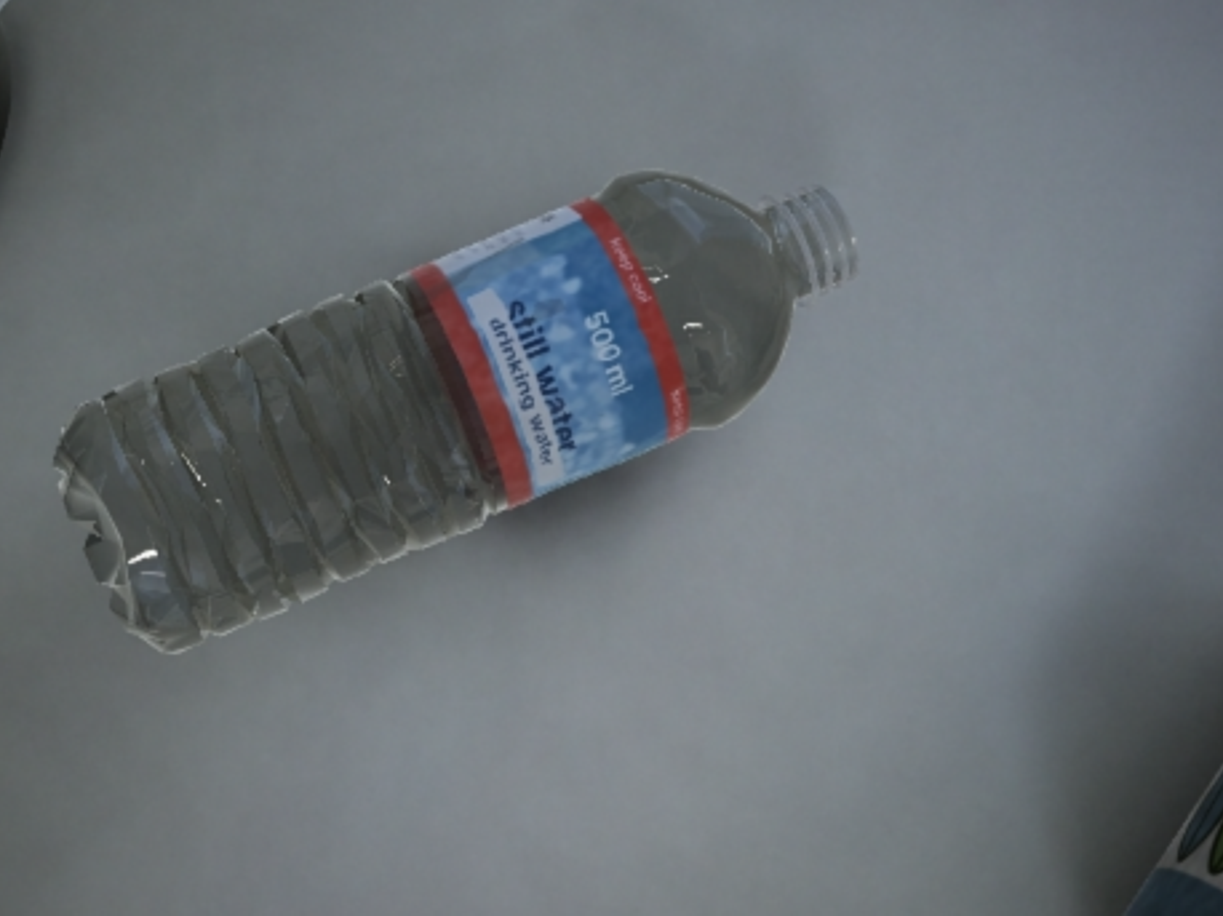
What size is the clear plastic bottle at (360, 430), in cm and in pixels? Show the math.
True size ~ 19.4 cm
Edge pixels: (83, 547), (851, 225)
Size in pixels = sqrt((851 - 83)**2 + (547 - 225)**2) = 833 px
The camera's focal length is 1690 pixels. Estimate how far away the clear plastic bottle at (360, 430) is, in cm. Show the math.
Depth = focal length * true size / size in pixels = 1690 * 19.4 / 833 = 39.4 cm
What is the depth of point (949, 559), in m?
0.411
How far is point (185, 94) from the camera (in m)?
0.493
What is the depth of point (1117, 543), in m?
0.409
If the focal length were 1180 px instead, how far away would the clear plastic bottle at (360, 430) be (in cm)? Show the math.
Depth = focal length * true size / size in pixels = 1180 * 19.4 / 833 = 27.5 cm
